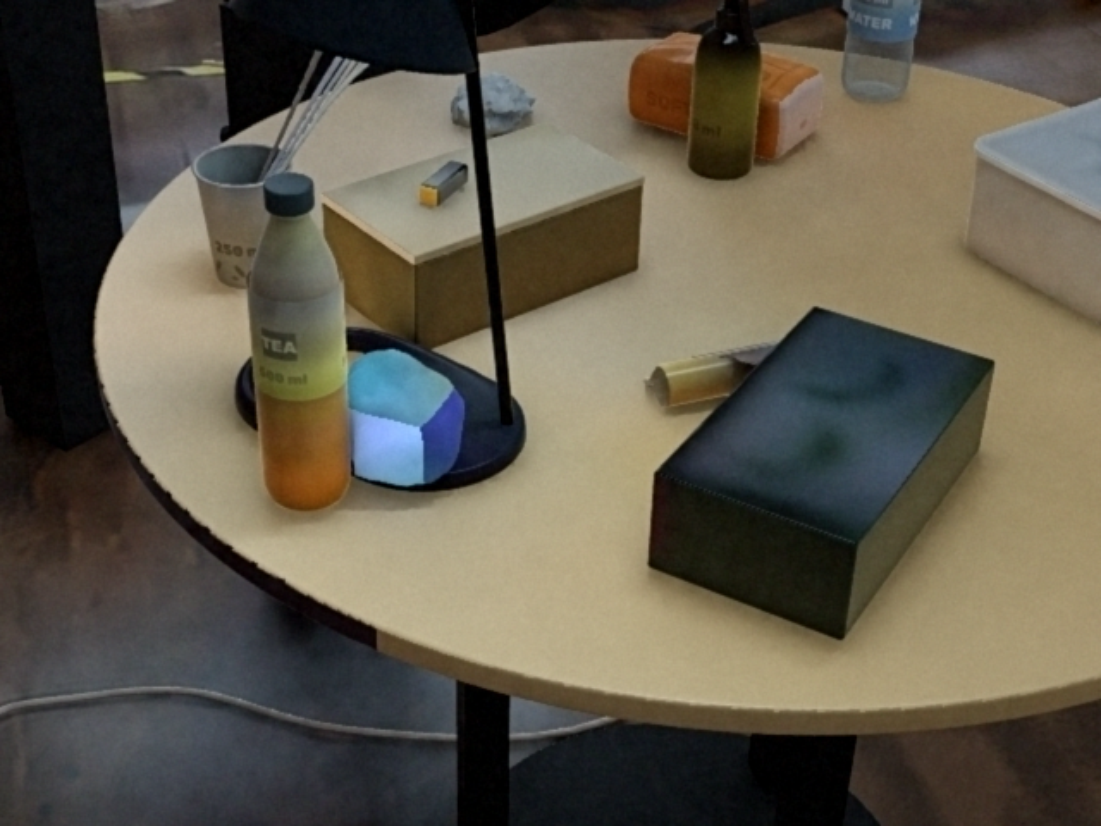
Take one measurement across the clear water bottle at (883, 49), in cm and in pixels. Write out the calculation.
True size ≈ 6.6 cm
Opposite edges: (845, 45), (913, 53)
Size in the image = √((913 - 845)² + (53 - 45)²) = 68 px
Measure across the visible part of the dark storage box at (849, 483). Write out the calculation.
True size ≈ 15.4 cm
Opposite edges: (726, 395), (918, 533)
Size in the image = √((918 - 726)² + (533 - 395)²) = 236 px
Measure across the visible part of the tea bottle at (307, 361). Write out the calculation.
True size ≈ 6.0 cm
Opposite edges: (253, 364), (347, 360)
Size in the image = √((347 - 253)² + (364 - 360)²) = 94 px
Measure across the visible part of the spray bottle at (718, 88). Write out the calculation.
True size ≈ 6.1 cm
Opposite edges: (691, 86), (760, 92)
Size in the image = √((760 - 691)² + (92 - 86)²) = 69 px
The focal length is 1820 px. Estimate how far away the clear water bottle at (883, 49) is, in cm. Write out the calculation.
Depth = focal length × true size / size in the image = 1820 × 6.6 / 68 = 176.6 cm
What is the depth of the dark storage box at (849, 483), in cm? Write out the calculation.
Depth = focal length × true size / size in the image = 1820 × 15.4 / 236 = 118.8 cm
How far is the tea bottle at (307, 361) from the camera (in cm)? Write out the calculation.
Depth = focal length × true size / size in the image = 1820 × 6.0 / 94 = 116.2 cm
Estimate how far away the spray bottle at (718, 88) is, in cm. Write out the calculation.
Depth = focal length × true size / size in the image = 1820 × 6.1 / 69 = 160.9 cm
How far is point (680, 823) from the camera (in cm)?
197.4
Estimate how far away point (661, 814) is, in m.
1.984
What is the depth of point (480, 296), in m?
1.402
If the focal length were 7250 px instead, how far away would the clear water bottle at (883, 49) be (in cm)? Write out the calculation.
Depth = focal length × true size / size in the image = 7250 × 6.6 / 68 = 703.7 cm
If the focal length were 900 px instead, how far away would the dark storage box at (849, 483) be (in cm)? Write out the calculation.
Depth = focal length × true size / size in the image = 900 × 15.4 / 236 = 58.7 cm
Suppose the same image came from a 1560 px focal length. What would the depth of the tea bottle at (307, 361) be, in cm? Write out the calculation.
Depth = focal length × true size / size in the image = 1560 × 6.0 / 94 = 99.6 cm
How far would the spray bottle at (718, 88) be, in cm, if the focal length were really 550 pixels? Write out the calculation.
Depth = focal length × true size / size in the image = 550 × 6.1 / 69 = 48.6 cm
